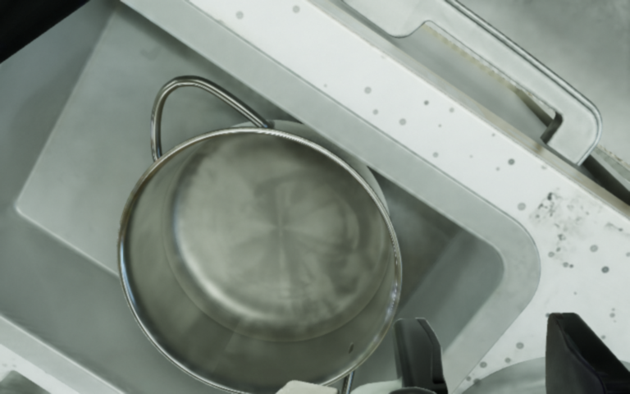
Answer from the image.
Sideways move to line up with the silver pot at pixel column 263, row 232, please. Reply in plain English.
7.4 cm to the left to line up with the silver pot.
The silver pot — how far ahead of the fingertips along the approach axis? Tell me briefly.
Roughly 20.3 cm ahead of the tips.
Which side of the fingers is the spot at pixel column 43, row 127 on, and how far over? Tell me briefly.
It comes to 18.7 cm to the left.
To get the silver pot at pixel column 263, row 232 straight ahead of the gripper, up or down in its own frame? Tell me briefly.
It's down.
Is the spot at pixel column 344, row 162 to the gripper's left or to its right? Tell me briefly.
It's left for the spot at pixel column 344, row 162.
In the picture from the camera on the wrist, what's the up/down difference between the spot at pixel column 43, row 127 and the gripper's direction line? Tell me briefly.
Should be 2.4 cm up.
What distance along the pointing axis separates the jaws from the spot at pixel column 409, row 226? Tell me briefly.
The spot at pixel column 409, row 226 is 19.7 cm ahead.
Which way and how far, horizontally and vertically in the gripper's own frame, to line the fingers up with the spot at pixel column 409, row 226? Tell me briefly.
It's 0.2 cm to the right and 2.5 cm down.
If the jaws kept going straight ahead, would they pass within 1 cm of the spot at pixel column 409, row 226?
no
